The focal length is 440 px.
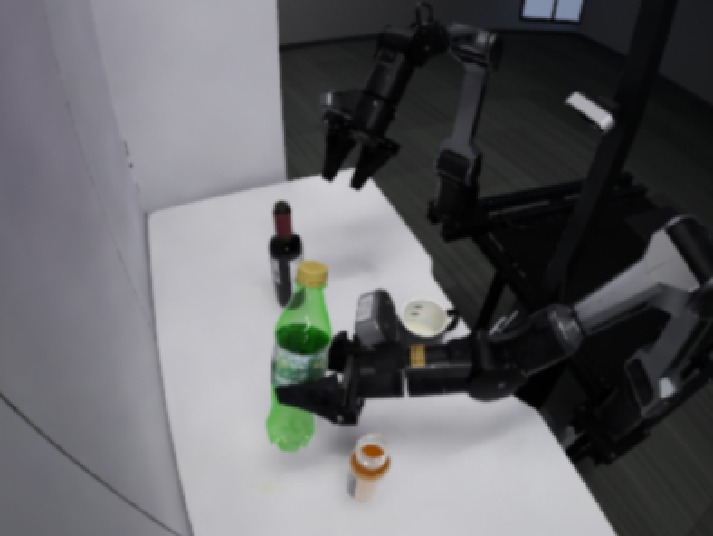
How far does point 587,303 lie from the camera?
398 mm

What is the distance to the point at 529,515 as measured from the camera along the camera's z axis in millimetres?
578

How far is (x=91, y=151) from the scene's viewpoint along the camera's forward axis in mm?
554

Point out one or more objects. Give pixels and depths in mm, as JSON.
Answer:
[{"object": "orange juice", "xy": [364, 486], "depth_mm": 521}, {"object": "green soda bottle", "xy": [308, 341], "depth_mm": 438}]

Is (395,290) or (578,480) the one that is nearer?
(578,480)

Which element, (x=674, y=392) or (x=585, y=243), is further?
(x=585, y=243)

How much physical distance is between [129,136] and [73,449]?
816mm

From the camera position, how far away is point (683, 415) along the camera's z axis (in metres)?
1.442

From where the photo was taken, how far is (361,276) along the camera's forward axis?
924 mm

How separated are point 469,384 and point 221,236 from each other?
0.731 meters

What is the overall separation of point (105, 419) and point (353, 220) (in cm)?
76.7

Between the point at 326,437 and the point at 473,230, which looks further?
the point at 473,230

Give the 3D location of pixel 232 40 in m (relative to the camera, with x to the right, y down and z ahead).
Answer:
(-0.277, -0.509, 0.865)

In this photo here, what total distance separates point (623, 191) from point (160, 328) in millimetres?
1367

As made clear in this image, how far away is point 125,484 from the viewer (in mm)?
368

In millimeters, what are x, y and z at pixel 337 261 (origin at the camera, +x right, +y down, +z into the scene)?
(-41, -14, 950)

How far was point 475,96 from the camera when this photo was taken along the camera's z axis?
830 mm

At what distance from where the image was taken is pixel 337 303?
86.9cm
